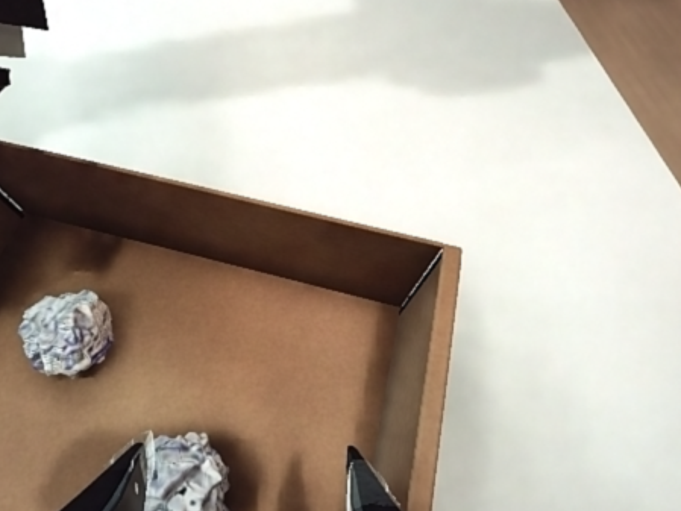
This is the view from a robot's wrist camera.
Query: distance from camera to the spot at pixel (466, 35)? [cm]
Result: 29.0 cm
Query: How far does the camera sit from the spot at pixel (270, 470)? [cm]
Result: 15.6 cm
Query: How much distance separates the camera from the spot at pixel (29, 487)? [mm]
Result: 140 mm
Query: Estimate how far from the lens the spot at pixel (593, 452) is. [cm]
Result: 17.9 cm
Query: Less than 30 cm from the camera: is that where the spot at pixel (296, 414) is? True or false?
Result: true
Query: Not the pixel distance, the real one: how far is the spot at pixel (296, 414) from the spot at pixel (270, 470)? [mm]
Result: 23 mm
